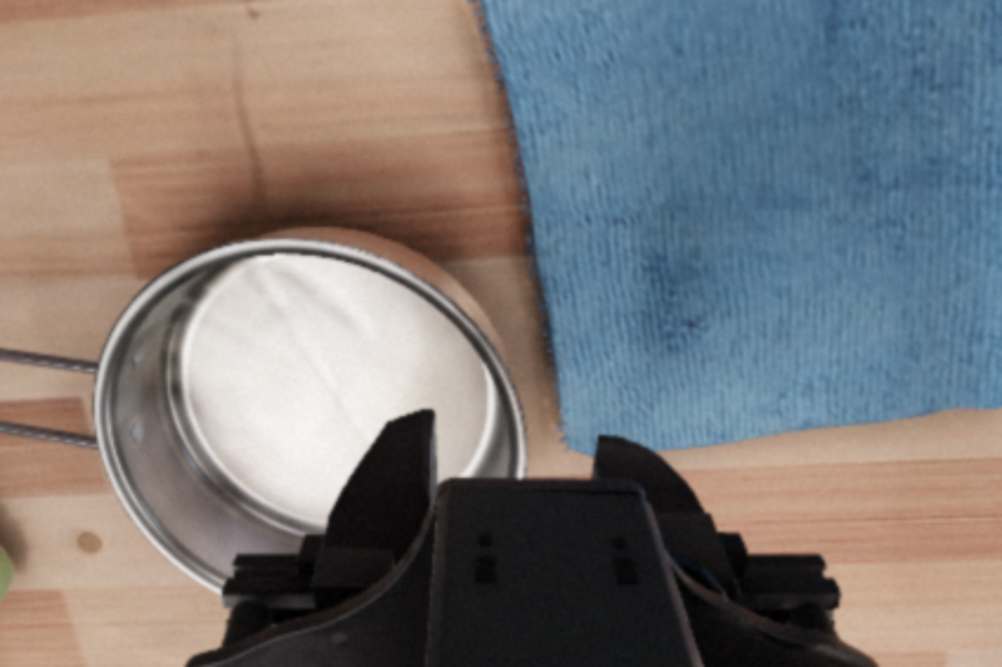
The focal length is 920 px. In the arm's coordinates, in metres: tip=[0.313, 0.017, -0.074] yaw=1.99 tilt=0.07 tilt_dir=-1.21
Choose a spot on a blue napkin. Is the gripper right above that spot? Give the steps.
Blue napkin: pixel (856, 145)
Going straight down, the gripper lands at: (517, 444)
Error right in the picture ≈ 0.069 m
Error up in the picture ≈ 0.062 m
Picture right, in the arm's axes = (cos(yaw), sin(yaw)) = (cos(1.99), sin(1.99)) = (-0.407, 0.913)
Picture up, in the arm's axes = (-sin(yaw), cos(yaw)) = (-0.913, -0.407)
Move = error right * picture right + error up * picture up = 0.069 * (-0.407, 0.913) + 0.062 * (-0.913, -0.407) = (-0.085, 0.038) m
Target = tip + move = (0.313, 0.017) + (-0.085, 0.038) = (0.228, 0.055) m
Distance to move = sqrt((-0.085)^2 + 0.038^2) = 0.093 m
Lined up (within 0.02 m)? 0.093 >= 0.02, so no
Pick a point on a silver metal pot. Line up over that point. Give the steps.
Silver metal pot: pixel (282, 320)
Going straight down, the gripper lands at: (517, 444)
Error right in the picture ≈ -0.058 m
Error up in the picture ≈ 0.016 m
Picture right, in the arm's axes = (cos(yaw), sin(yaw)) = (cos(1.99), sin(1.99)) = (-0.407, 0.913)
Picture up, in the arm's axes = (-sin(yaw), cos(yaw)) = (-0.913, -0.407)
Move = error right * picture right + error up * picture up = -0.058 * (-0.407, 0.913) + 0.016 * (-0.913, -0.407) = (0.009, -0.059) m
Target = tip + move = (0.313, 0.017) + (0.009, -0.059) = (0.322, -0.042) m
Distance to move = sqrt(0.009^2 + (-0.059)^2) = 0.060 m
Lined up before moving (within 0.02 m)? 0.060 >= 0.02, so no
